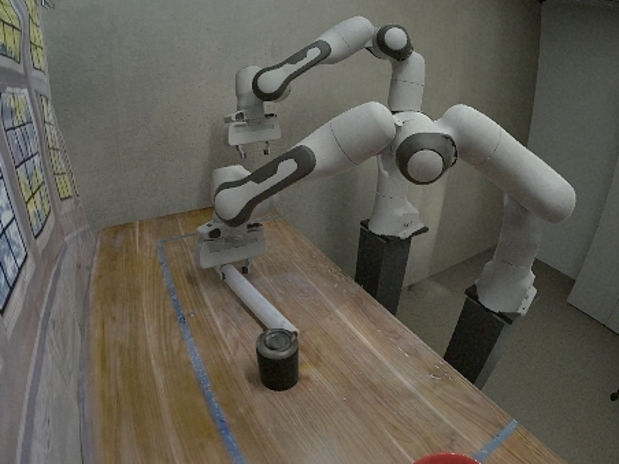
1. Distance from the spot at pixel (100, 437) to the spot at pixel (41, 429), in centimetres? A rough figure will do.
18cm
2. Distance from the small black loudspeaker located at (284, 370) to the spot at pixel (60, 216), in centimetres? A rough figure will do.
66cm
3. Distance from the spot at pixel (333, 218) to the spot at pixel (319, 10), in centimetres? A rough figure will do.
103cm
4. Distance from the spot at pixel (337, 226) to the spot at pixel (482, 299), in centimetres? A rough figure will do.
102cm
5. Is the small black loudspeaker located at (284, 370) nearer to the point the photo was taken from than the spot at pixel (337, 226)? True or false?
true
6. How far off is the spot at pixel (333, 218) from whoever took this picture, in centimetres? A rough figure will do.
169cm
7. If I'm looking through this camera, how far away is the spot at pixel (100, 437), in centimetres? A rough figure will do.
42cm
